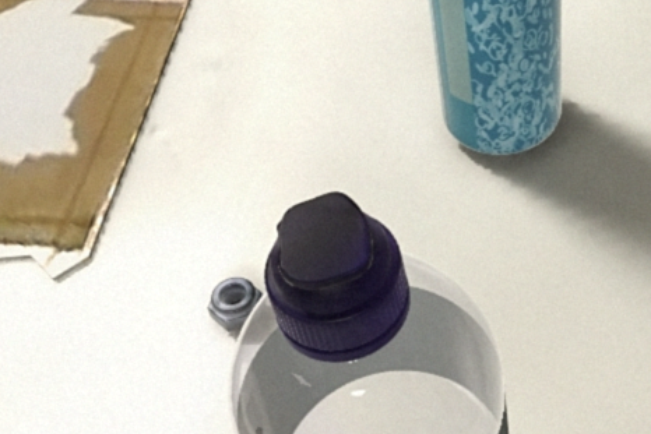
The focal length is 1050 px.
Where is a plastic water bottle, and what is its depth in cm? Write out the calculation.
Location: (322, 399)
Opposite edges: (227, 392), (502, 371)
Apparent span = sqrt((502 - 227)^2 + (392 - 371)^2) = 276 px
True span ≈ 6.8 cm
Depth = focal length * true span / apparent span = 1050 * 6.8 / 276 = 25.9 cm
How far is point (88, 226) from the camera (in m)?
0.54
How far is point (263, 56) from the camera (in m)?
0.62
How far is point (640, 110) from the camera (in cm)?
57.5
